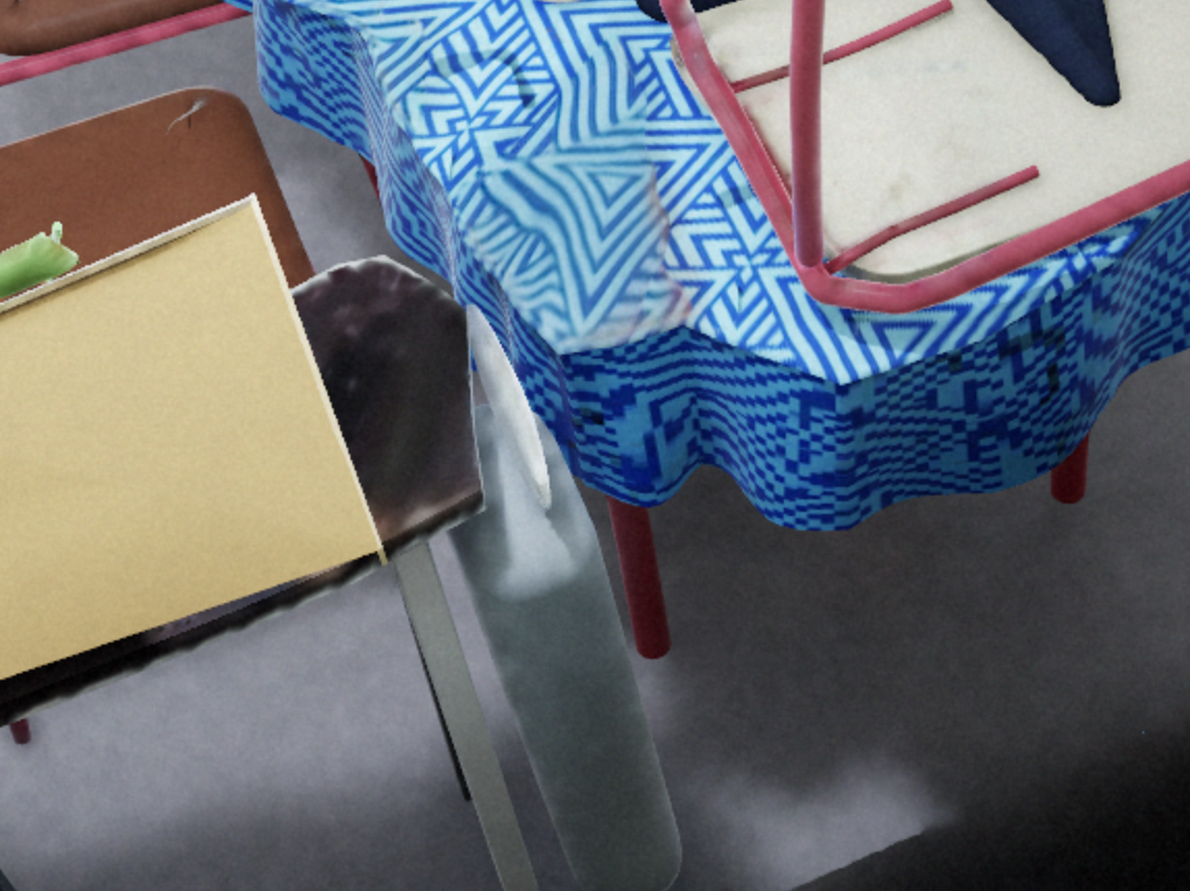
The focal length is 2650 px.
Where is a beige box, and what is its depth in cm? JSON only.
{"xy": [154, 359], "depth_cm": 198.1}
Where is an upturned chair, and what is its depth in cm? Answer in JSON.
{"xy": [938, 183], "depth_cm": 221.3}
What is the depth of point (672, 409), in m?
2.278
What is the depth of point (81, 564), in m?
1.969
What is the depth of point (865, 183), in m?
2.219
